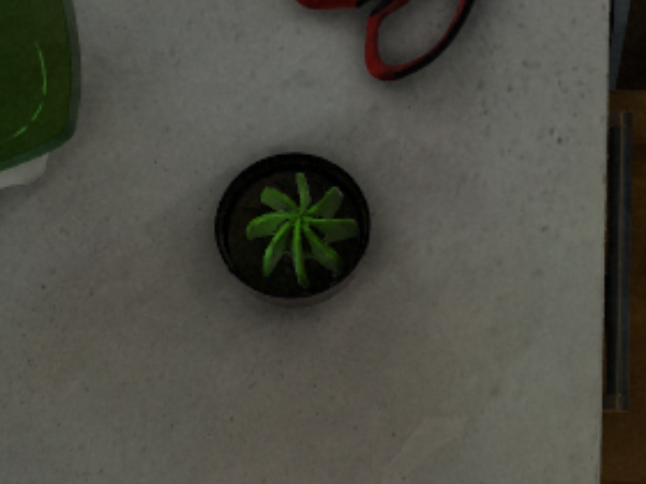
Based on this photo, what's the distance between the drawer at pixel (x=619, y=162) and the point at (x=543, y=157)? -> approximately 0.08 meters
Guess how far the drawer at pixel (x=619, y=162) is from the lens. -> approximately 2.78 meters
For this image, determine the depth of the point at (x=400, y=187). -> approximately 2.70 meters
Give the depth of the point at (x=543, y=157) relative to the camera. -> approximately 2.70 meters
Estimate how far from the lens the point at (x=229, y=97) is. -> approximately 2.72 meters
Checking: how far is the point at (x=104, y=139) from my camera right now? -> approximately 2.71 meters
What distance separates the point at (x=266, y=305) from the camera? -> approximately 2.69 meters
